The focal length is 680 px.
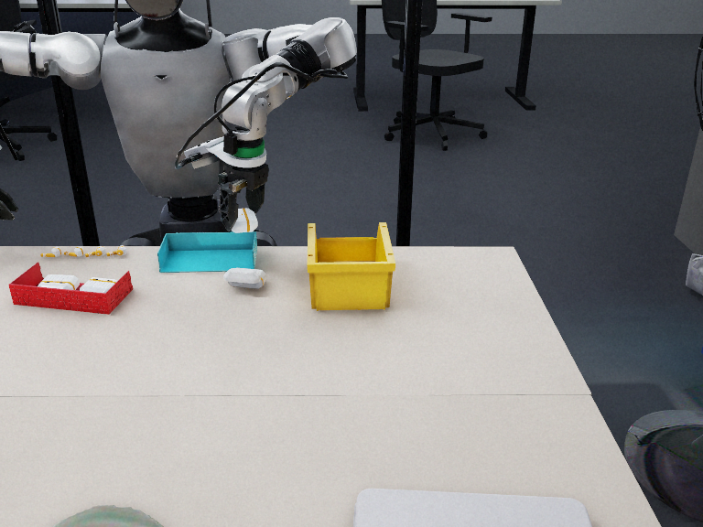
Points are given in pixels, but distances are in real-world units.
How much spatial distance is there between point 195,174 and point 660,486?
4.243 ft

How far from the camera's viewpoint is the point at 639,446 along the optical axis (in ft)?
5.73

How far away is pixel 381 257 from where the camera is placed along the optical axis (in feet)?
3.30

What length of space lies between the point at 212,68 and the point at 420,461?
2.393 feet

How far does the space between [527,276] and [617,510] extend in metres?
0.47

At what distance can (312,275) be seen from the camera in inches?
36.96

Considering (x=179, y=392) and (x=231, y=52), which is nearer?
(x=179, y=392)

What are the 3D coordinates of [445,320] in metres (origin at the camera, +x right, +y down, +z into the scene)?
(0.129, 0.079, 0.942)

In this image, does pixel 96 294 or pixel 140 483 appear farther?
pixel 96 294

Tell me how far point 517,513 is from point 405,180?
5.206 feet

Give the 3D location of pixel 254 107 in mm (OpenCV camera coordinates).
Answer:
(-129, -207, 907)

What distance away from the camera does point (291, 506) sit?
64.4 cm

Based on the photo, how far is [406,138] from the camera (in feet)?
6.77

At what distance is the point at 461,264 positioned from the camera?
1092 mm

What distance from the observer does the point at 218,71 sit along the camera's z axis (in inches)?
44.09

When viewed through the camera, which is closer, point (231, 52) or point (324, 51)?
point (324, 51)

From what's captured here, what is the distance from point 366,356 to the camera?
34.02 inches
